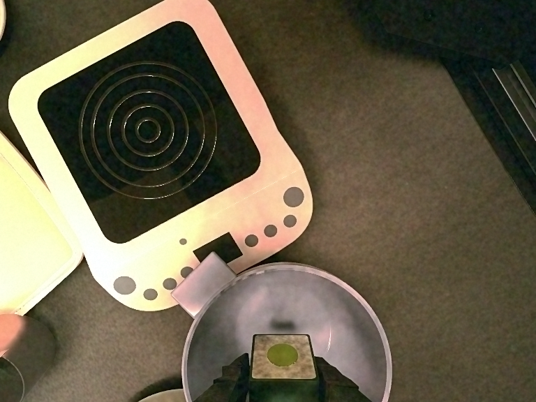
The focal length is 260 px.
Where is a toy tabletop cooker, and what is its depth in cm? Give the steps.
Location: (190, 185)
Endpoints: (60, 211), (265, 102)
Size in pixels = √((265 − 60)² + (211 − 102)²) = 232 px
Actual size ≈ 15.0 cm
Distance = focal length × actual size / size in pixels = 260 × 15.0 / 232 = 16.8 cm
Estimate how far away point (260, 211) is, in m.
0.174
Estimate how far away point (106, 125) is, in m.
0.170
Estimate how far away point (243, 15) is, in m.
0.204
